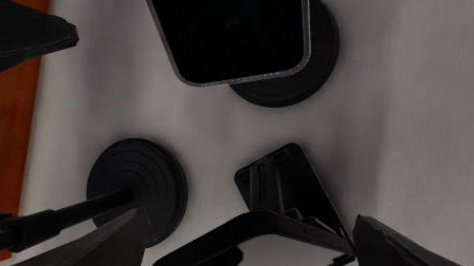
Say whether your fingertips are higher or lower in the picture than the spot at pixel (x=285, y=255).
higher
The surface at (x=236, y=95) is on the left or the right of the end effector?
left
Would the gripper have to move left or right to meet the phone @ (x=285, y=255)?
right
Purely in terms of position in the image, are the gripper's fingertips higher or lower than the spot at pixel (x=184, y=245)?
higher
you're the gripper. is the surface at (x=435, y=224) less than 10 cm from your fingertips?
no
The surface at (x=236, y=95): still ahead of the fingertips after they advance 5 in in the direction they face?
yes
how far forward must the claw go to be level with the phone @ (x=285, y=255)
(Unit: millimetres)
about 21 mm
